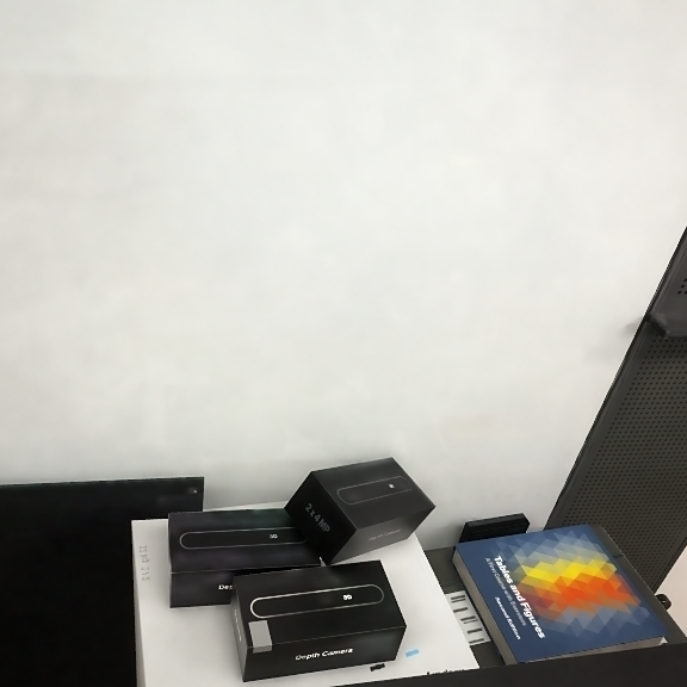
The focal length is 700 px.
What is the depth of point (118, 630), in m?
1.22
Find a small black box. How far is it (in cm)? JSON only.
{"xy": [338, 507], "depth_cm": 91.8}
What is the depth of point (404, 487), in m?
1.04
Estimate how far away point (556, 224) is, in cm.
89.5
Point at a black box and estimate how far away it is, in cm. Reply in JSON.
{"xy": [266, 544], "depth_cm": 95.0}
